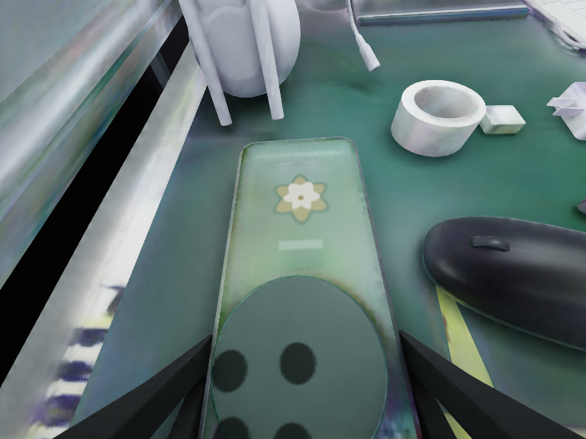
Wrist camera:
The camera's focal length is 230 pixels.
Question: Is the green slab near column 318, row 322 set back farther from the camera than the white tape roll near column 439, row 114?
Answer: no

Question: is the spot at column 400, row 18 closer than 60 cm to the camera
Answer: yes

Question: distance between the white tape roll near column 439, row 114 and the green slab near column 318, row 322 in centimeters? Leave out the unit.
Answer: 19.5

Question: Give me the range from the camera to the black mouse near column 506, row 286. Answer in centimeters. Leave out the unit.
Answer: 10.2

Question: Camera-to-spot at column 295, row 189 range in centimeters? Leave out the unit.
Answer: 13.0

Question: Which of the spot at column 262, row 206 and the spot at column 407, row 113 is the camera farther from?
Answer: spot at column 407, row 113

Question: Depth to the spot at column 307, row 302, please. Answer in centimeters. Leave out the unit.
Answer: 9.5

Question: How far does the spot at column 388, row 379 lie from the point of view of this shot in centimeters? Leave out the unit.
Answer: 8.2

